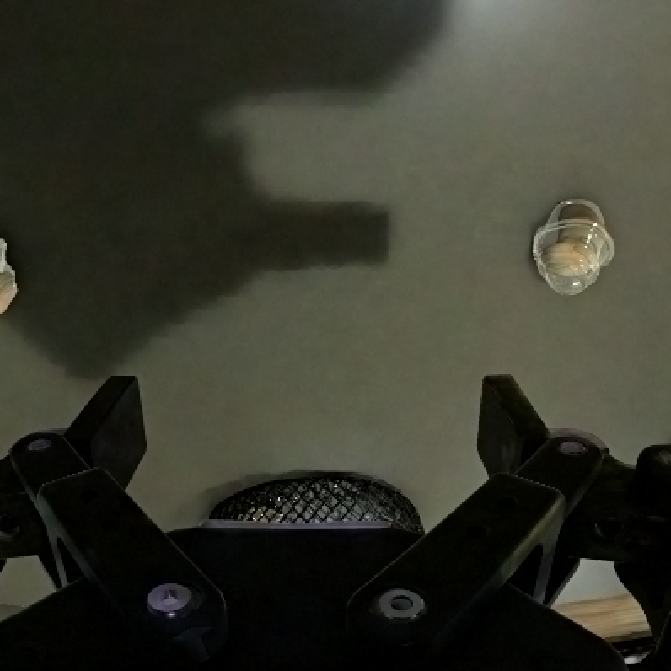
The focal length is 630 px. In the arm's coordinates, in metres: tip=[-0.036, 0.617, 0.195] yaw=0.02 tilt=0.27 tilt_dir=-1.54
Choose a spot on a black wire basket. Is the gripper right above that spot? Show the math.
Black wire basket: pixel (246, 499)
Going straight down, the gripper lands at: (319, 179)
Offset right in the image ≈ -0.056 m
Offset up in the image ≈ -0.234 m
Image right, in the arm's axes = (cos(yaw), sin(yaw)) = (cos(0.02), sin(0.02)) = (1.000, 0.020)
Image up, in the arm's axes = (-sin(yaw), cos(yaw)) = (-0.020, 1.000)
Move = offset right × image right + offset up × image up = -0.056 × (1.000, 0.020) + (-0.234) × (-0.020, 1.000) = (-0.051, -0.235) m
Goal = tip + move = (-0.036, 0.617) + (-0.051, -0.235) = (-0.087, 0.382) m
Length of the move = √((-0.051)² + (-0.235)²) = 0.240 m
Lined up (within 0.02 m)? 0.240 ≥ 0.02, so no
